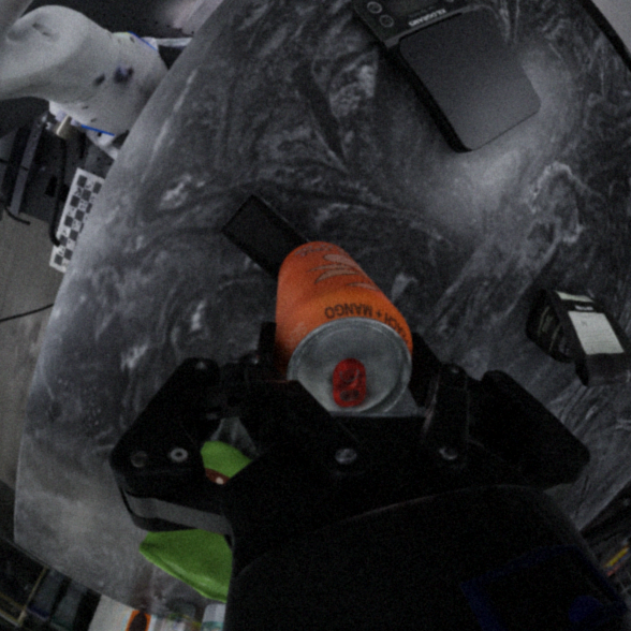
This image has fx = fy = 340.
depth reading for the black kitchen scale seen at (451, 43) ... 23.6 cm
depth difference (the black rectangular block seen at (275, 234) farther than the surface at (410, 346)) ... 13.9 cm
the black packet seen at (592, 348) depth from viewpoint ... 28.8 cm
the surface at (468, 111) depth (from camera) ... 26.1 cm
